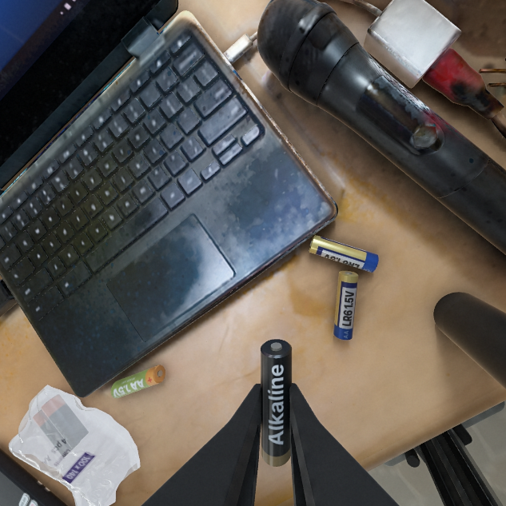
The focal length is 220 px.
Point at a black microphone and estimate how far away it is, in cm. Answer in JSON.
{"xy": [365, 91], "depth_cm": 13.3}
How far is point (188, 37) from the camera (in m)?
0.177
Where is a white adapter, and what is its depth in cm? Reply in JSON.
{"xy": [416, 31], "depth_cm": 14.7}
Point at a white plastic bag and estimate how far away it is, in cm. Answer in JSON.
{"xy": [83, 450], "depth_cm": 20.8}
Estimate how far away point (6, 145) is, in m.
0.194
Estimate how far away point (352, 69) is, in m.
0.131
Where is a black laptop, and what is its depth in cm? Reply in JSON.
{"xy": [108, 227], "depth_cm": 19.7}
